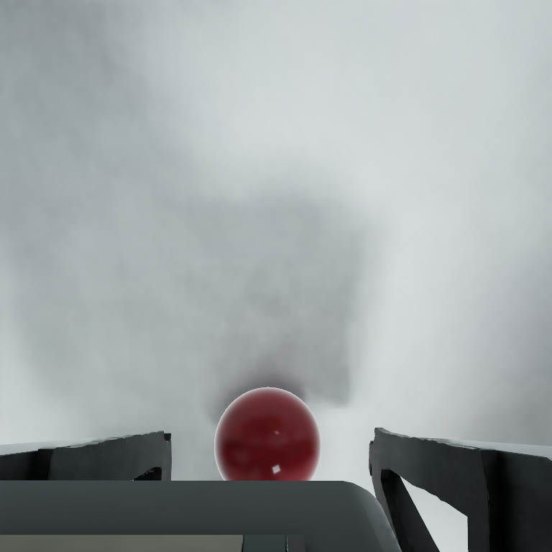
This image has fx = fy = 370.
Query: Report the depth value at the red ball @ (274, 435). Answer in meters. Return JSON.
Result: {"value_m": 0.110}
Query: How far away does point (540, 483) sit from the point where this was shot? Answer in meters. Return JSON.
Result: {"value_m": 0.050}
Query: Distance, point (540, 483) to the red ball @ (274, 435)? Answer in meters. Return JSON.
Result: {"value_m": 0.073}
Query: What's the distance to point (66, 451) from the camera position? Answer in meters. Return JSON.
Result: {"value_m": 0.061}
Query: Verify: point (278, 500) has smaller depth from the camera than point (250, 443). Return JSON.
Result: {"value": true}
